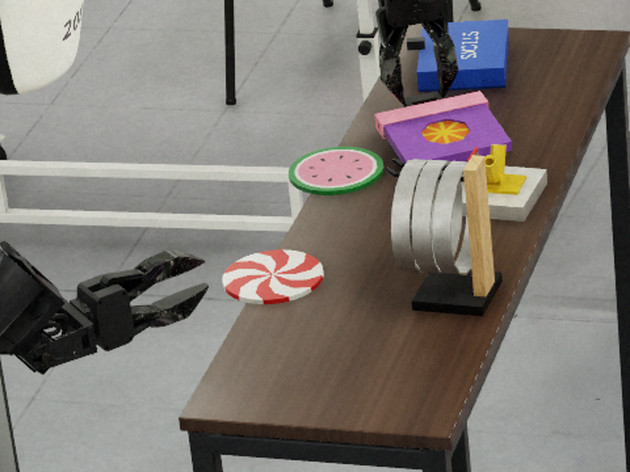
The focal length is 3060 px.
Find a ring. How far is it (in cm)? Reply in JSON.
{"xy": [444, 239], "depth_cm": 378.2}
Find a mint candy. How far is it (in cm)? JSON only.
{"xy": [272, 278], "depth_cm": 398.3}
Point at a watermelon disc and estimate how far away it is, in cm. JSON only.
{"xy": [361, 167], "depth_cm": 423.3}
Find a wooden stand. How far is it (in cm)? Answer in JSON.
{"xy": [481, 275], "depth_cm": 384.9}
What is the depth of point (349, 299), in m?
3.926
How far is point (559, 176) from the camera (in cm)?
415.7
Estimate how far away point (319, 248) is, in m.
4.055
